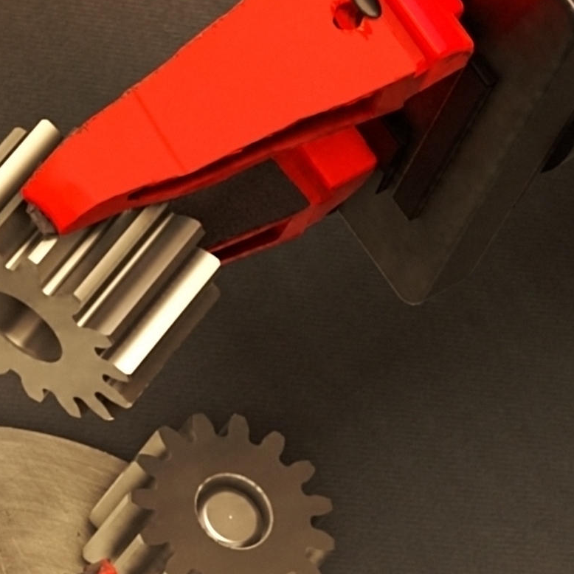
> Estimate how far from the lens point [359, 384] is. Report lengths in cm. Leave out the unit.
80
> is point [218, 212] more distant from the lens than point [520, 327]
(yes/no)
No.
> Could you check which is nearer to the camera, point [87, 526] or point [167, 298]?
point [167, 298]
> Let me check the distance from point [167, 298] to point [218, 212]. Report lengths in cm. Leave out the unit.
5
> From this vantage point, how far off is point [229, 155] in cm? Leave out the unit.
59
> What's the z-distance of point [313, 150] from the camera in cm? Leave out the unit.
66
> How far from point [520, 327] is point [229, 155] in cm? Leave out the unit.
24
